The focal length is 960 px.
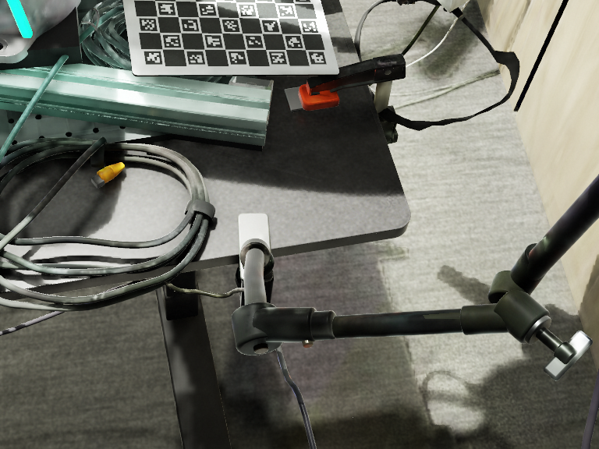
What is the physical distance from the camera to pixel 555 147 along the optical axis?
174.7 centimetres

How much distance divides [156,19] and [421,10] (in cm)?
123.1

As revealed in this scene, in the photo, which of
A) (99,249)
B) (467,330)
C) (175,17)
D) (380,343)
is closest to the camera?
(467,330)

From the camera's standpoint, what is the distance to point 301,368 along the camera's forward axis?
1.635m

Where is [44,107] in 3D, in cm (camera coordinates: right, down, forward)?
(-24.1, -11.0, 90.8)

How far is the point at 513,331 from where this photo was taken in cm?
56.3

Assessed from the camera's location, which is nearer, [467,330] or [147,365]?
[467,330]

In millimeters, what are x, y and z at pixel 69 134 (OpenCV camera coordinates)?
(-218, -86, 914)

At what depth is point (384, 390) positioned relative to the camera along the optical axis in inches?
64.03

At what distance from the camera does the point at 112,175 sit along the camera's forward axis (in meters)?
0.887

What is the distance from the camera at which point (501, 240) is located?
1786 millimetres

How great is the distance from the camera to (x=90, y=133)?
91.1 cm

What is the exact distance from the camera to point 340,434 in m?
1.583

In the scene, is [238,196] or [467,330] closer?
[467,330]

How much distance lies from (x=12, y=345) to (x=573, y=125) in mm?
1030

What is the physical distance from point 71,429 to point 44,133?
2.564 feet

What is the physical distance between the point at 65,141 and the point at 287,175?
21.0 centimetres
